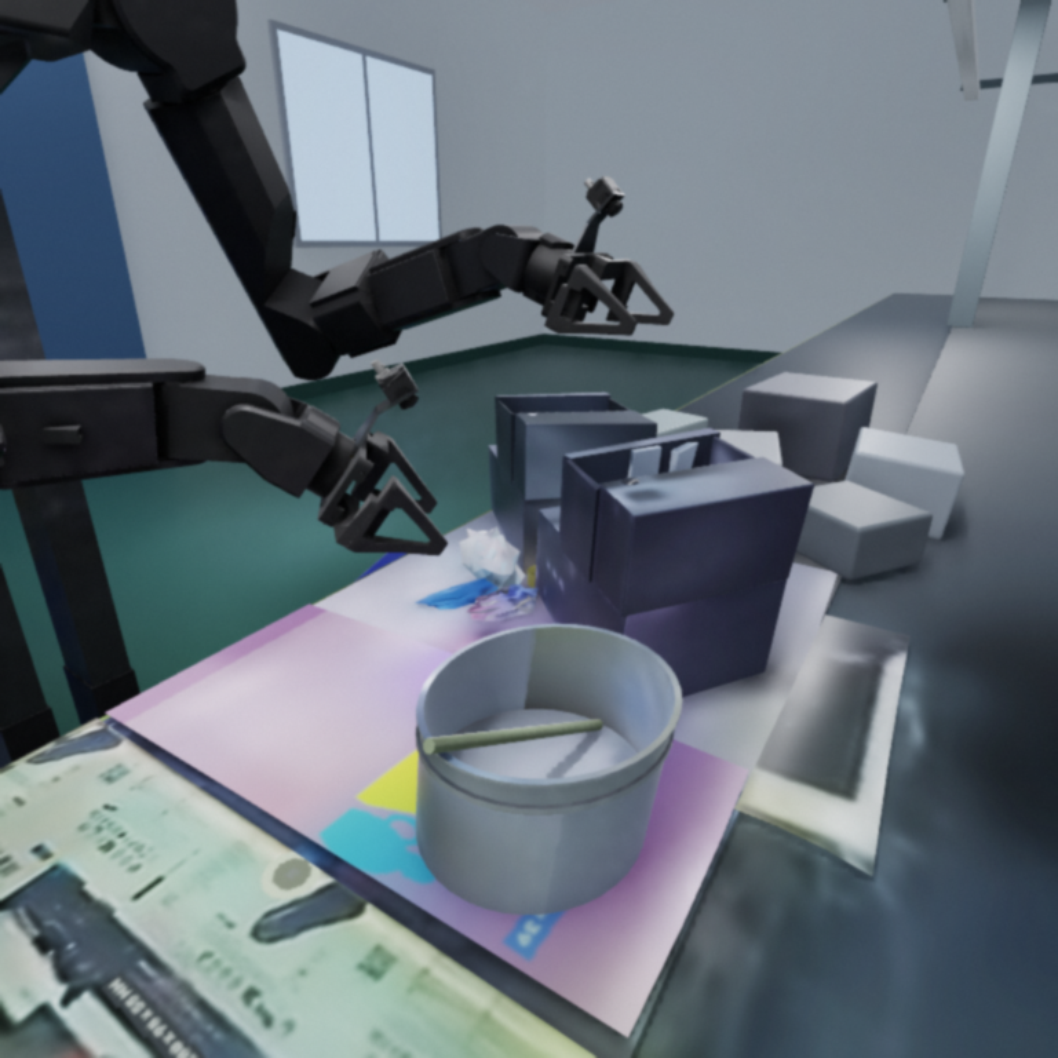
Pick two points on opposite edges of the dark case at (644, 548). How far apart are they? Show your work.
Actual size ≈ 20.4 cm
Endpoints: (538, 521), (785, 585)
Size in the image = √((785 − 538)² + (585 − 521)²) = 255 px
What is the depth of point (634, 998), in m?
0.294
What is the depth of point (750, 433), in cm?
88.1
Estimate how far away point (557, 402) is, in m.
0.720
